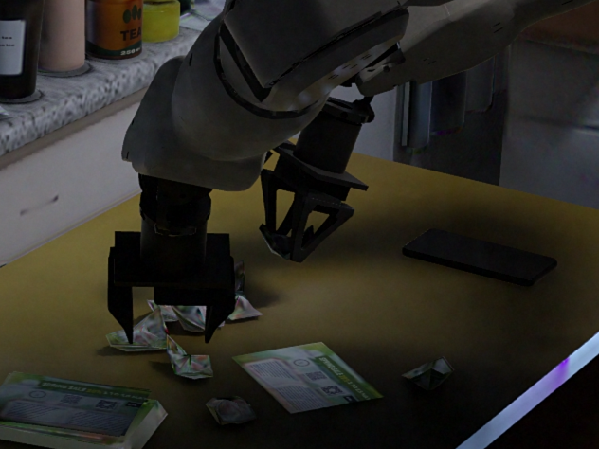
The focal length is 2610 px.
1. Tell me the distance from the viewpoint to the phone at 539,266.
2.84 m from the camera.
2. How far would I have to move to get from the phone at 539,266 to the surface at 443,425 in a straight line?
Around 0.40 m.
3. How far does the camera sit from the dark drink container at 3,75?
Roughly 2.77 m from the viewpoint.
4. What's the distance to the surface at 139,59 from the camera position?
I'd estimate 2.93 m.
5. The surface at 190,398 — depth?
2.52 m, roughly.
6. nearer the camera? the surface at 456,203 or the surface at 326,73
The surface at 326,73 is nearer.
